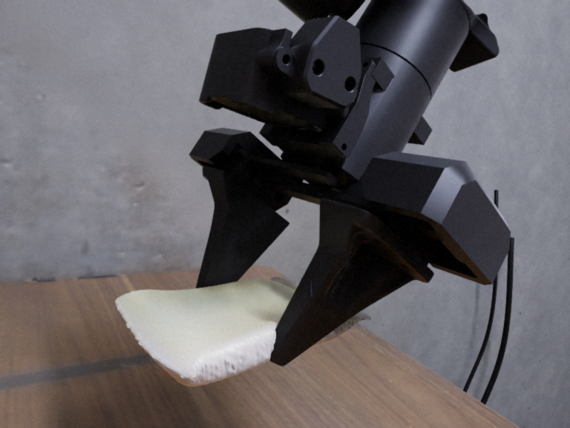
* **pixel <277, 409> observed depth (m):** 0.36
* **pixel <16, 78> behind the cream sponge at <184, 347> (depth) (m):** 0.32
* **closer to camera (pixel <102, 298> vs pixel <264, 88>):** pixel <264, 88>
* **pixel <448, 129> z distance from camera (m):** 0.87
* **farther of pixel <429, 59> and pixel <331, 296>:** pixel <429, 59>
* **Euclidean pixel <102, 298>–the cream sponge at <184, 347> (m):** 0.38
